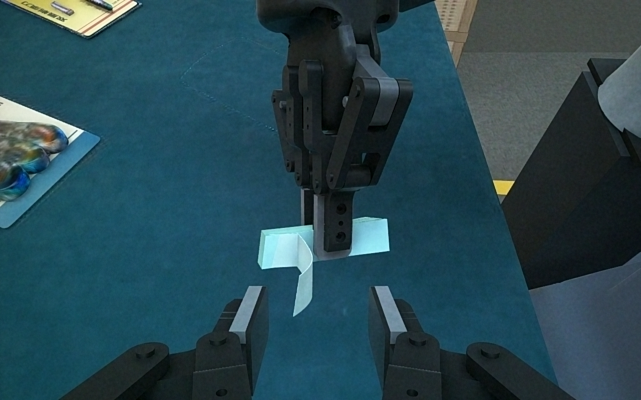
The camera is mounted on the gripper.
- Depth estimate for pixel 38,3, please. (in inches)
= 24.0
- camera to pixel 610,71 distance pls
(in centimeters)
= 51.7
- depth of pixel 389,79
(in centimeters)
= 18.1
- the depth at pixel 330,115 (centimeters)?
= 21.3
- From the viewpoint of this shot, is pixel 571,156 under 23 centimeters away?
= No
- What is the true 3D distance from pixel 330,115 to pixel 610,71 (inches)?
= 18.7
